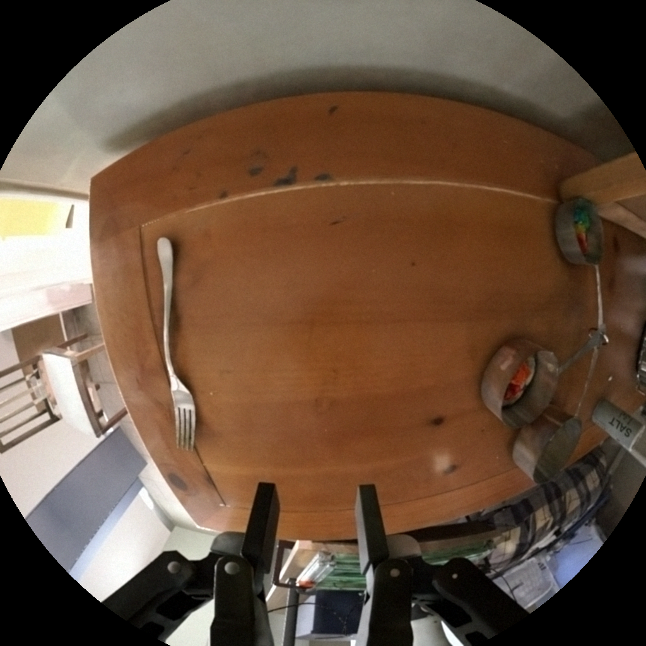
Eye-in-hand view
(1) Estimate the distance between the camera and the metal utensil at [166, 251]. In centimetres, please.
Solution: 15 centimetres
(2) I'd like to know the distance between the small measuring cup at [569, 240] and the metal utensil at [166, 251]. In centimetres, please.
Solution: 33 centimetres
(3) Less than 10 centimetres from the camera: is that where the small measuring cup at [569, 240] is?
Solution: no
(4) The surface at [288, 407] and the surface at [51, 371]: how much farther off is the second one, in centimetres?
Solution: 52 centimetres
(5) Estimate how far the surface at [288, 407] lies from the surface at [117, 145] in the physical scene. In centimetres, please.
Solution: 33 centimetres
